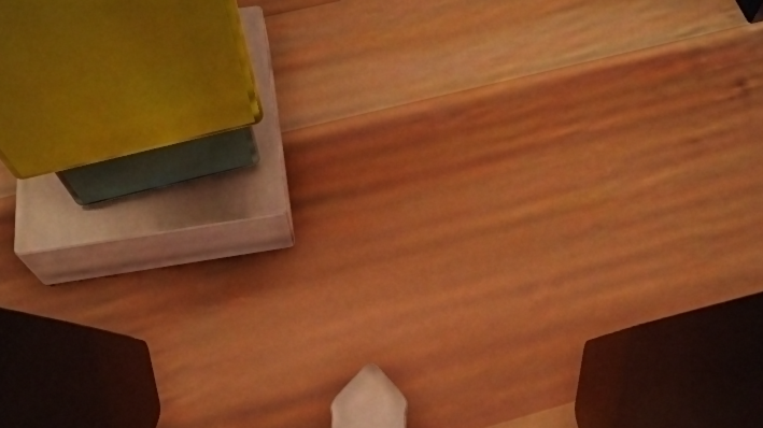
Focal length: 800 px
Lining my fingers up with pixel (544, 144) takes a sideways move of 0.03 m to the right.
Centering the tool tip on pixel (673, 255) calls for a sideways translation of 0.05 m to the right.
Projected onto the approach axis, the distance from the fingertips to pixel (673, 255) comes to 0.04 m.
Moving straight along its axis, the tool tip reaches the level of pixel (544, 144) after 0.06 m.
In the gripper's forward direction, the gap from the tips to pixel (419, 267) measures 0.04 m.
